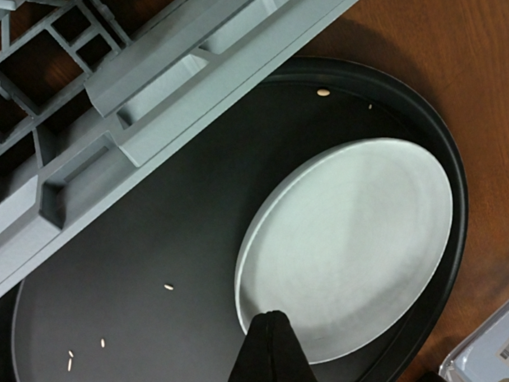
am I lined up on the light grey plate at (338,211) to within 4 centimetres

No

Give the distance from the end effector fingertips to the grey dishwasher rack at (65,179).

~9.2 centimetres

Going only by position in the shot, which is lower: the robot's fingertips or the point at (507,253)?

The robot's fingertips

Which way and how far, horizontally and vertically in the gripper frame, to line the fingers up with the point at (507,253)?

25.9 centimetres to the right, 19.2 centimetres down

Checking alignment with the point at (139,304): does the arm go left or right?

Left

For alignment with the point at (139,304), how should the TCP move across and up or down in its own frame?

7.8 centimetres to the left, 11.4 centimetres down

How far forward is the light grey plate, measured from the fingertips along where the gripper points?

~19.7 centimetres

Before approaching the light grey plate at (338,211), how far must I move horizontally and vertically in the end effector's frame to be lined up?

5.4 centimetres to the right, 8.1 centimetres down

